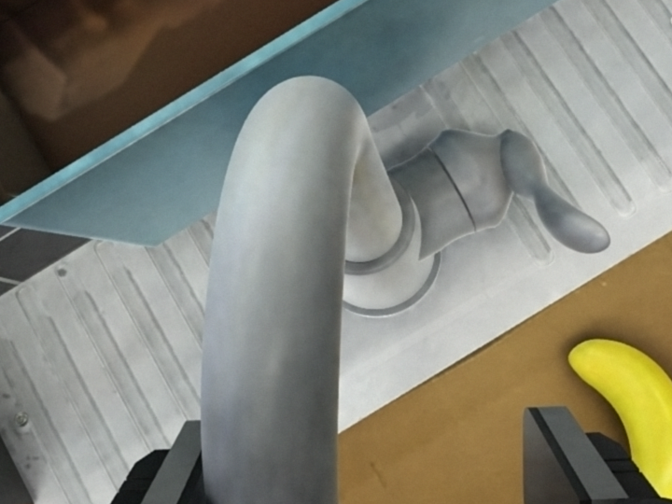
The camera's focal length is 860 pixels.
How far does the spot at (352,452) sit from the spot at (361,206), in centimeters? Somewhere around 25.9 cm.
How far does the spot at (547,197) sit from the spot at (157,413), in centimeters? Somewhere around 17.5 cm.
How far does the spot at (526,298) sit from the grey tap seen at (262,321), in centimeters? Somewhere around 22.8 cm.
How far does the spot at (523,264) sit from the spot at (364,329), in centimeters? Somewhere around 6.6 cm.
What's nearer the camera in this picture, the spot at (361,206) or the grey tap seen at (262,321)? Going with the grey tap seen at (262,321).
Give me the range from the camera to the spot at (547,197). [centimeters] That's 25.3 cm.
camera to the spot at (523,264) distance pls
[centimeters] About 33.0 cm from the camera.
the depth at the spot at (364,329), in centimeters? Its depth is about 33.3 cm.
